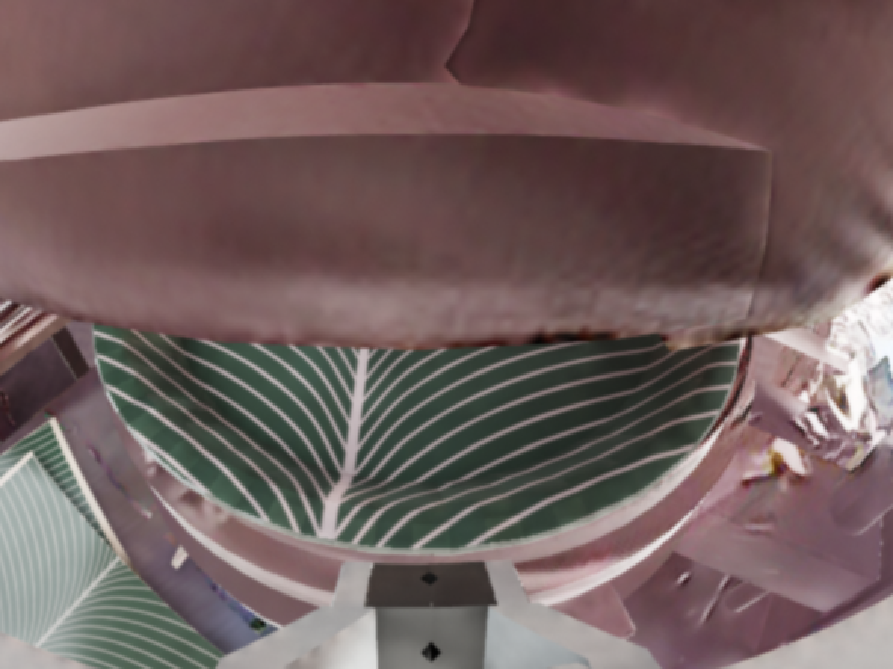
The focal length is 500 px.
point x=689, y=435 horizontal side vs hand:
right
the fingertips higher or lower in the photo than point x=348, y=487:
lower
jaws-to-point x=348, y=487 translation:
left by 21 mm, up by 0 mm, forward by 58 mm
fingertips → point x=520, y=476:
71 mm
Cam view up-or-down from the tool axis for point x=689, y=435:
up
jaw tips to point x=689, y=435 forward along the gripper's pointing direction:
54 mm
